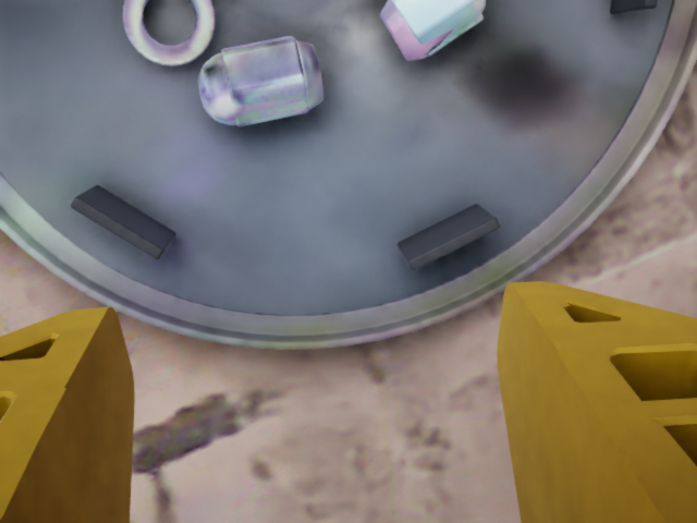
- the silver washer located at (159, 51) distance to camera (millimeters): 209
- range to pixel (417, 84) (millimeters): 219
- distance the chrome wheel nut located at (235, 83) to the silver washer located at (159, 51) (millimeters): 27
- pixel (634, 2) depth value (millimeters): 196
